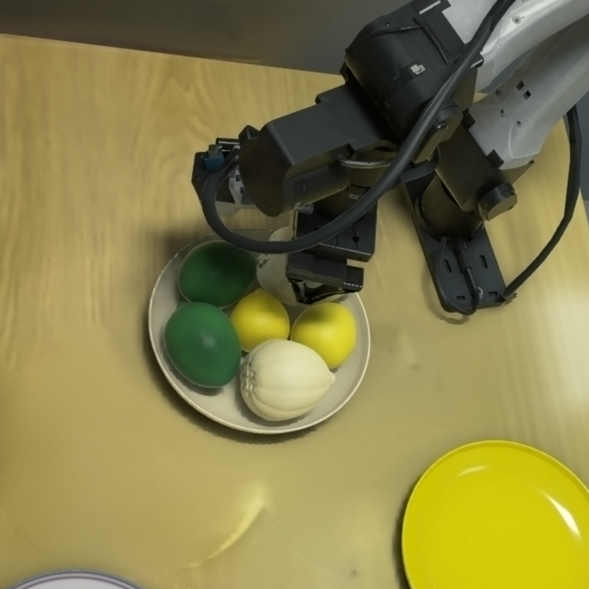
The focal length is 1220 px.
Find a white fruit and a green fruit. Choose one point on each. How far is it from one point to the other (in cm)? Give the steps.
White fruit: at (282, 392), depth ≈ 98.7 cm
Green fruit: at (204, 355), depth ≈ 98.8 cm
Offset in the image plane ≈ 7.0 cm
Depth offset = 98.8 - 98.7 = 0.1 cm
Total distance = sqrt(offset in the image plane^2 + depth offset^2) = sqrt(7.0^2 + 0.1^2) = 7.0 cm
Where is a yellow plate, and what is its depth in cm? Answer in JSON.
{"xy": [518, 563], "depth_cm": 106.6}
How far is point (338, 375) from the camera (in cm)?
107.6
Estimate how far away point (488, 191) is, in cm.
109.4
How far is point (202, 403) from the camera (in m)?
1.016
